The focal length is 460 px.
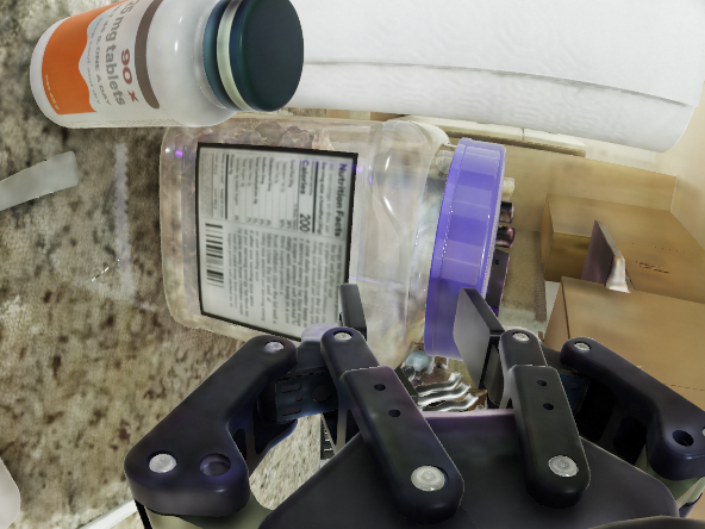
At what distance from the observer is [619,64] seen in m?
0.195

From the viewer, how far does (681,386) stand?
1122 mm

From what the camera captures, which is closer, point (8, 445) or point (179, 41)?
point (179, 41)

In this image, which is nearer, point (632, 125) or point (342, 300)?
point (342, 300)

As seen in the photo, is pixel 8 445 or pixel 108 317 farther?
pixel 108 317

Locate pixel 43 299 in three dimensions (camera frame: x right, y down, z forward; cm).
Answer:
(-13.7, 1.6, 17.1)

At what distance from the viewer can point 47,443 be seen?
0.580ft

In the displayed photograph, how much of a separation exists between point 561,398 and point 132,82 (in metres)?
0.147

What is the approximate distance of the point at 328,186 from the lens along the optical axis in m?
0.192

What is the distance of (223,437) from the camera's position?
0.268 ft

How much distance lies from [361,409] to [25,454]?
18.3 centimetres

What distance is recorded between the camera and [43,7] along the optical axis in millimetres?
137

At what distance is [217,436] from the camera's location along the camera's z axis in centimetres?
8.2

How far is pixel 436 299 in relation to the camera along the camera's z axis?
18.9cm

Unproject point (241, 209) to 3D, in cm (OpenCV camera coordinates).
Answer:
(-5.2, -2.6, 21.0)

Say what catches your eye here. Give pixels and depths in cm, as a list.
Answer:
- white paper towel roll (581, 4): 18.9 cm

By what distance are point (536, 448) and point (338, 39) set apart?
238mm

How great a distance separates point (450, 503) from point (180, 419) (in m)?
0.055
